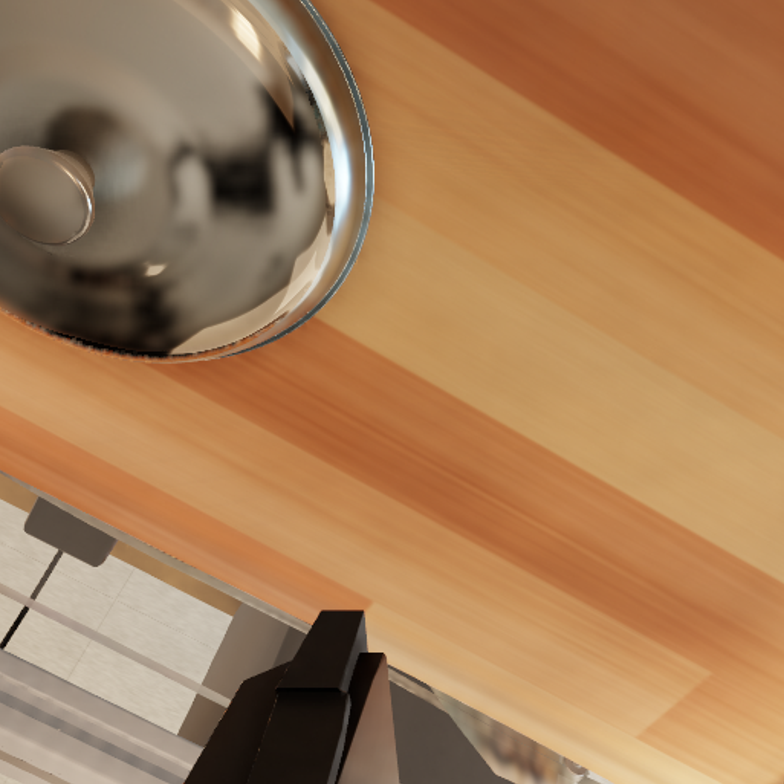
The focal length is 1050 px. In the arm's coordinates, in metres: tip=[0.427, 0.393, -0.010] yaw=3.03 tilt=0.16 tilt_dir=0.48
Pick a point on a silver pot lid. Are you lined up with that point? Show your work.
Silver pot lid: at (42, 138)
Where the gripper would land: (630, 338)
Error right in the picture ≈ -0.091 m
Error up in the picture ≈ 0.039 m
Picture right, in the arm's axes = (cos(yaw), sin(yaw)) = (cos(3.03), sin(3.03)) = (-0.994, 0.111)
Picture up, in the arm's axes = (-sin(yaw), cos(yaw)) = (-0.111, -0.994)
Move = error right × picture right + error up × picture up = -0.091 × (-0.994, 0.111) + 0.039 × (-0.111, -0.994) = (0.086, -0.049) m
New position = tip + move = (0.427, 0.393) + (0.086, -0.049) = (0.513, 0.344) m
Length of the move = √(0.086² + (-0.049)²) = 0.099 m
Lined up (within 0.02 m)? 0.099 ≥ 0.02, so no
